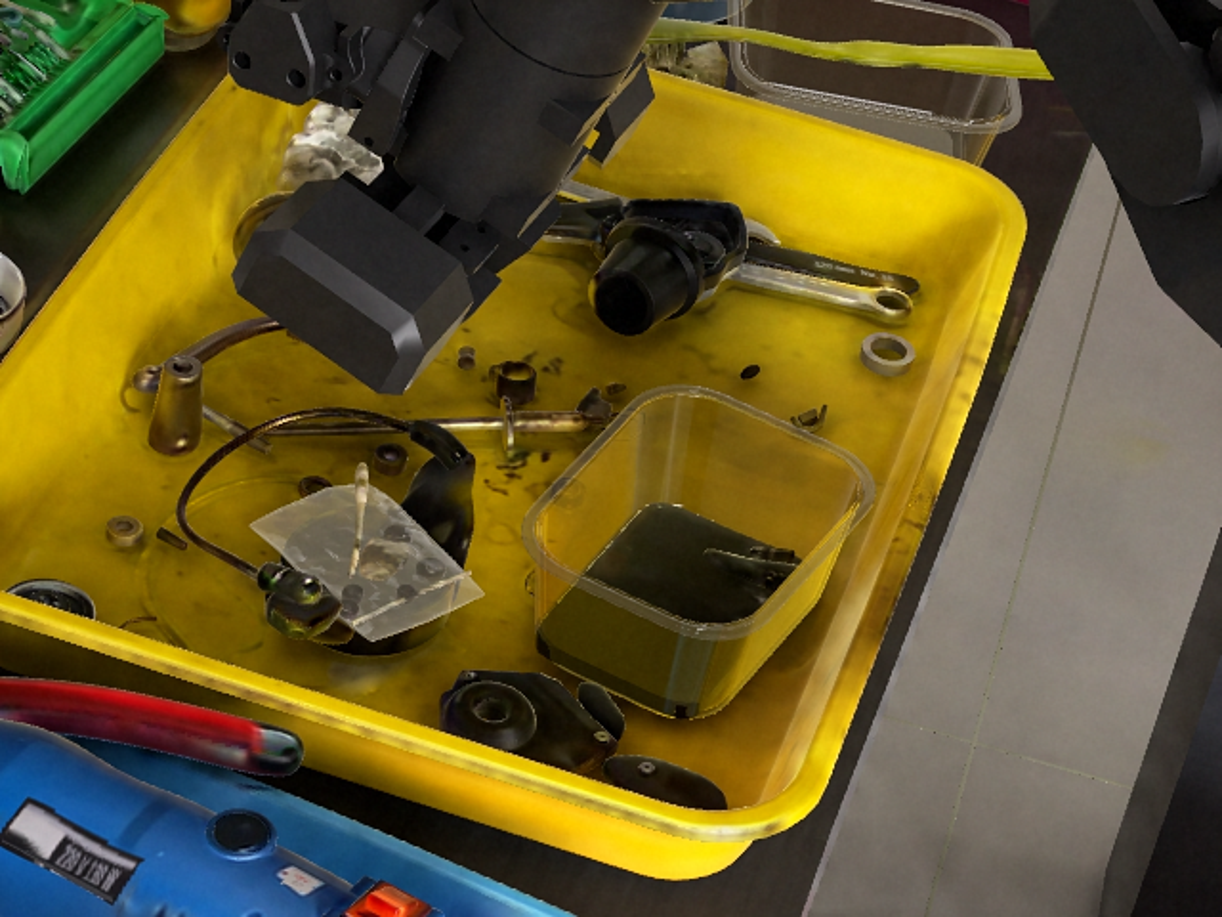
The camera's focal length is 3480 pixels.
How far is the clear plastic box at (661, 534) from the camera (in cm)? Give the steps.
Real size ≈ 8.9 cm
Edges: (559, 477), (805, 616)
Size in pixels = √((805 − 559)² + (616 − 477)²) = 283 px
Distance = focal length × real size / size in pixels = 3480 × 8.9 / 283 = 109.4 cm
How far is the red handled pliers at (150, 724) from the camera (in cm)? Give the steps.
Real size ≈ 1.4 cm
Edges: (145, 748), (156, 697)
Size in pixels = √((156 − 145)² + (748 − 697)²) = 52 px
Distance = focal length × real size / size in pixels = 3480 × 1.4 / 52 = 93.7 cm
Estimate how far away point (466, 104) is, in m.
1.031
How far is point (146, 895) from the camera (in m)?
0.871
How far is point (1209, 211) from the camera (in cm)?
76.8
